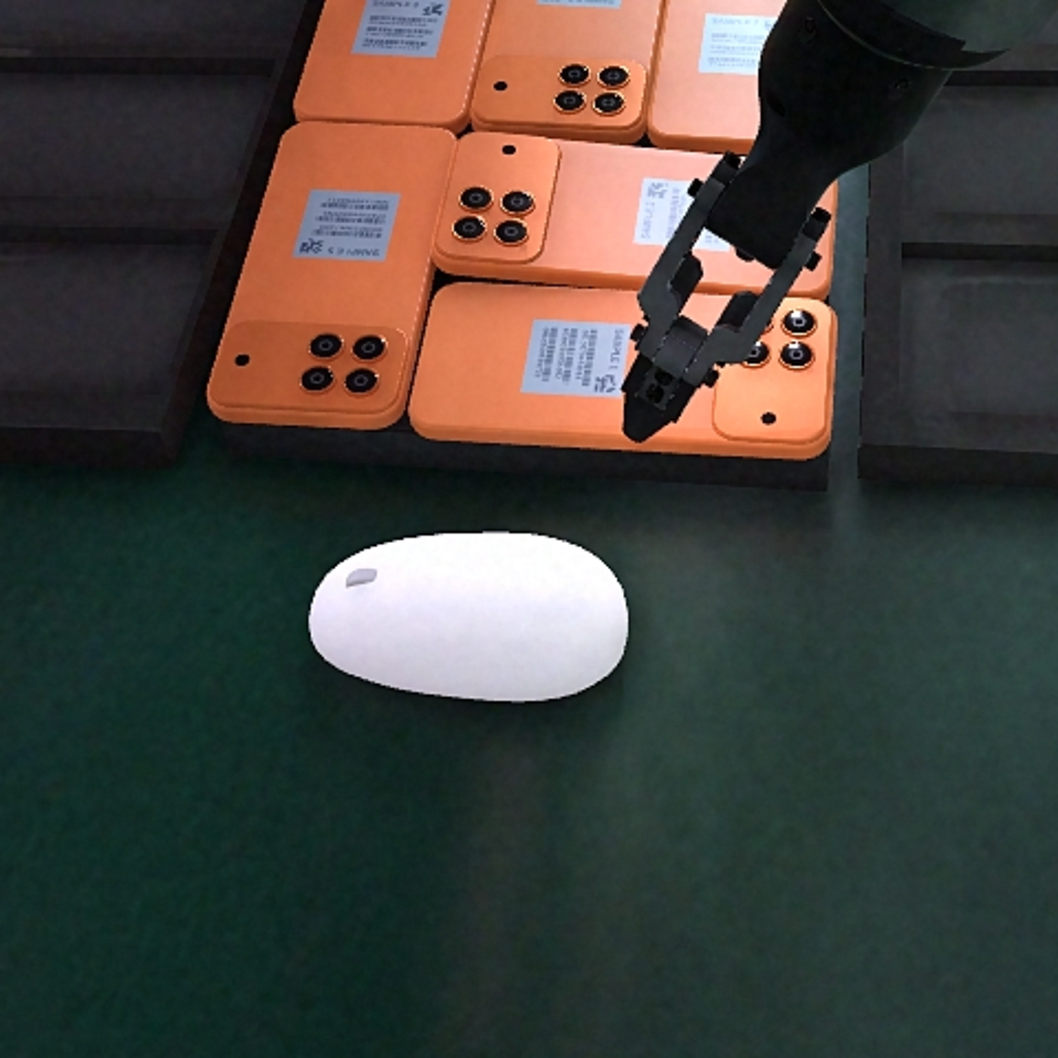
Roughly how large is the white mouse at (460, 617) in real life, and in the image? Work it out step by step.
Physical size ≈ 11.4 cm
Edge pixels: (309, 617), (627, 617)
Size in pixels = 627 - 309 = 318 px
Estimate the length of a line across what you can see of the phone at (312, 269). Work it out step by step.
Physical size ≈ 7.9 cm
Edge pixels: (247, 255), (429, 295)
Size in pixels = √((429 - 247)² + (295 - 255)²) = 186 px
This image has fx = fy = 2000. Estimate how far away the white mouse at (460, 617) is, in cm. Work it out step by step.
Depth = focal length · physical size / size in pixels = 2000 · 11.4 / 318 = 71.7 cm
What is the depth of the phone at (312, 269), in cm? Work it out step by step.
Depth = focal length · physical size / size in pixels = 2000 · 7.9 / 186 = 84.9 cm
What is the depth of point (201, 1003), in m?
0.644
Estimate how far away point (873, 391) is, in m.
0.784
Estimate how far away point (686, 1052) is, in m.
0.636
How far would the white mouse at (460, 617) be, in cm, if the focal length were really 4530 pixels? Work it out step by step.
Depth = focal length · physical size / size in pixels = 4530 · 11.4 / 318 = 162.4 cm
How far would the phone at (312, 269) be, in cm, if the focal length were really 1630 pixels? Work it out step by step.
Depth = focal length · physical size / size in pixels = 1630 · 7.9 / 186 = 69.2 cm
